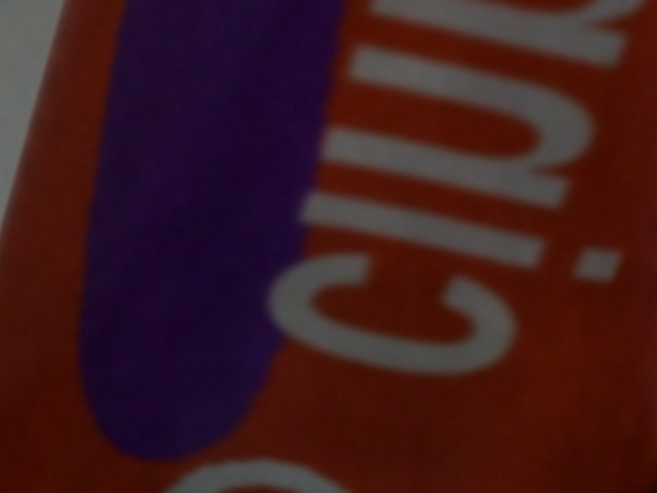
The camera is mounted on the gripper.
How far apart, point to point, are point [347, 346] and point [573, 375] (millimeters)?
12 millimeters.
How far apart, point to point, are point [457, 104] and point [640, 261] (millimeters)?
14 millimeters.
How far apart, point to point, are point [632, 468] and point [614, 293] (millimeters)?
13 millimeters.
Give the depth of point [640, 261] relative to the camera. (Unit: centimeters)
9.5 centimeters.
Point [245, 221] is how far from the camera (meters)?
0.091 meters.
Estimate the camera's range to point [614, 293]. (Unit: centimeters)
9.5 centimeters.
